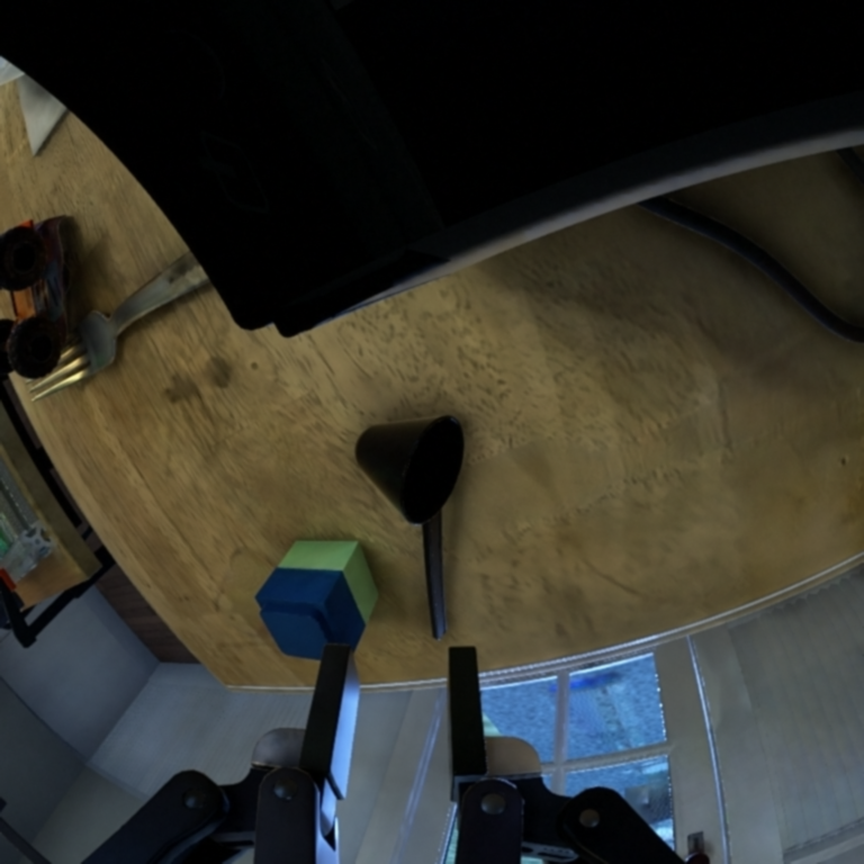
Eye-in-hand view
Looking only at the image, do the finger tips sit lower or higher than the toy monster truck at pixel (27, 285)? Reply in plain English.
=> The finger tips are lower in the image.
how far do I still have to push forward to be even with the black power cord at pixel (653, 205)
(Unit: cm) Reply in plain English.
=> To be level with the black power cord at pixel (653, 205), the gripper must still advance 4.6 cm.
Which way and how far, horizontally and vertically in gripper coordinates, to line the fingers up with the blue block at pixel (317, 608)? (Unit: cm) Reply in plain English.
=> The alignment correction needed for the blue block at pixel (317, 608) in the gripper's own frame is 3.3 cm to the left and 1.6 cm down.
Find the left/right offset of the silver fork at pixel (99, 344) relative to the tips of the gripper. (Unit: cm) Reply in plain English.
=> The left/right gap between the gripper fingers and the silver fork at pixel (99, 344) measures 15.1 cm to the left.
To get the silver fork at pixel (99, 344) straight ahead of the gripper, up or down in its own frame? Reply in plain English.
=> To aim directly at the silver fork at pixel (99, 344), the end effector must shift, in its own frame, up.
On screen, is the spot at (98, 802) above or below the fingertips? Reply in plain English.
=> The spot at (98, 802) appears below the fingertips in the photo.
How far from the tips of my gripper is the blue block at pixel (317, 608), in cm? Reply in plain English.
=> Right now, the blue block at pixel (317, 608) is 5.1 cm from the gripper tips.
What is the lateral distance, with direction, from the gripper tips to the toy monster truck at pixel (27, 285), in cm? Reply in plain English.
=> The lateral shift required before the jaws line up with the toy monster truck at pixel (27, 285) is 16.0 cm to the left.
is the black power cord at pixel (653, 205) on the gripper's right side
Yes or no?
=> Yes
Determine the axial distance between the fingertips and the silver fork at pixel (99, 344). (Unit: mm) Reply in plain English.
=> In the pointing direction, the distance still to close between the jaws and the silver fork at pixel (99, 344) is 99 mm.
